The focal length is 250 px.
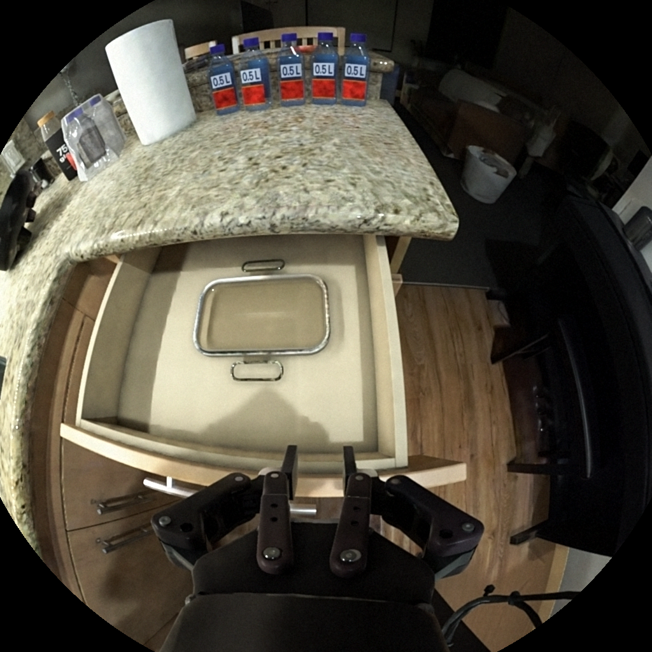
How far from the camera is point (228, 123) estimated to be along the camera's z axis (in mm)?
372

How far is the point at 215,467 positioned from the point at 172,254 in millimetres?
376

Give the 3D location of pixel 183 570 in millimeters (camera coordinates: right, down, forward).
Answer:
(-443, 759, 429)

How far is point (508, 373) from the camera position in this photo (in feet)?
3.389

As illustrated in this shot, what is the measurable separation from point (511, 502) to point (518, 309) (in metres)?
1.052

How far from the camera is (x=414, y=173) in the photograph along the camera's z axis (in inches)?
11.17

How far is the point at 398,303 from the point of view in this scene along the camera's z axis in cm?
118.1

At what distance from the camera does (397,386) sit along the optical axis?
0.758ft

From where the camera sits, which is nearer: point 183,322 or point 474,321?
point 183,322

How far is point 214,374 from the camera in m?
0.309

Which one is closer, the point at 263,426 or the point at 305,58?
the point at 263,426

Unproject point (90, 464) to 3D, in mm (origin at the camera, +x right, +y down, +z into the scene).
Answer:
(-440, 259, 276)

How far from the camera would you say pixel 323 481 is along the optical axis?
180mm

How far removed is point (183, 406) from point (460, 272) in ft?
4.673

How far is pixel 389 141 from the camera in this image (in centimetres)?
32.5

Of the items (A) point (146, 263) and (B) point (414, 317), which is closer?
(A) point (146, 263)

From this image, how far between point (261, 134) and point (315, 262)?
0.250 metres

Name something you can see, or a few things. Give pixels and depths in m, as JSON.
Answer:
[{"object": "translucent plastic bag", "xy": [114, 142], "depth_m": 0.348}, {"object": "clear lid", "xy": [305, 288], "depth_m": 0.349}, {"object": "water bottle", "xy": [255, 67], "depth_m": 0.296}, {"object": "white paper towel roll", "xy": [147, 107], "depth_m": 0.286}]
